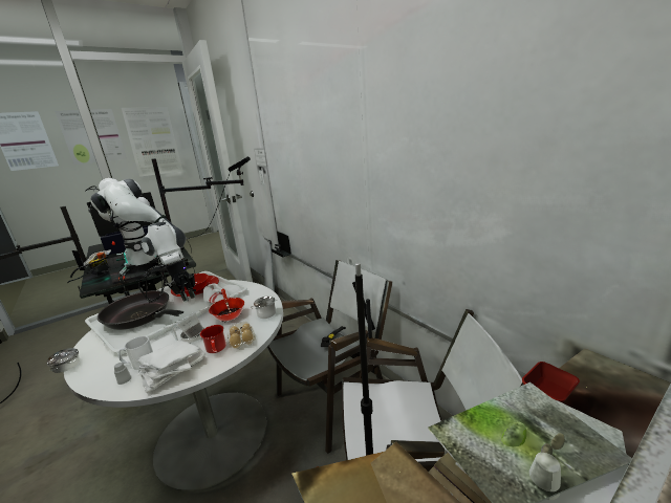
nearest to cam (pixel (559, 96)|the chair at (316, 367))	pixel (559, 96)
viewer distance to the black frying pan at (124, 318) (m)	1.59
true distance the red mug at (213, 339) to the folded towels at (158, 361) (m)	0.19
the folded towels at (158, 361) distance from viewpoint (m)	1.15
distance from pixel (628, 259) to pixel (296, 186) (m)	1.84
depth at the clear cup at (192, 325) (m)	1.36
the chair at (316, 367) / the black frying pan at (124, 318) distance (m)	0.98
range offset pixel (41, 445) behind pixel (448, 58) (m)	0.64
